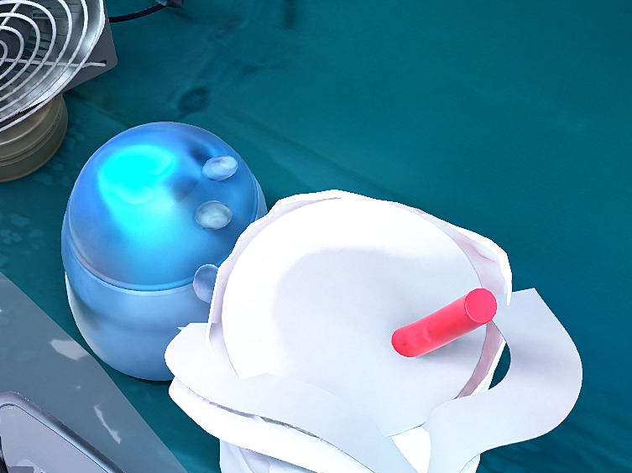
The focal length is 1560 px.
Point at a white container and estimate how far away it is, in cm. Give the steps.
Position in the image: (280, 296)
Edges: (237, 259), (480, 356)
Size in the image = √((480 − 237)² + (356 − 259)²) = 262 px
True size ≈ 9.6 cm
Depth = focal length × true size ÷ size in the image = 1560 × 9.6 ÷ 262 = 57.2 cm
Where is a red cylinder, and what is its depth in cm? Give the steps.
Position in the image: (484, 306)
Edges: (438, 310), (453, 340)
Size in the image = √((453 − 438)² + (340 − 310)²) = 34 px
True size ≈ 1.1 cm
Depth = focal length × true size ÷ size in the image = 1560 × 1.1 ÷ 34 = 50.5 cm
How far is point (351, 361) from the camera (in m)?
0.558
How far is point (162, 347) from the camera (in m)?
0.667
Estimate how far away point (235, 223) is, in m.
0.626
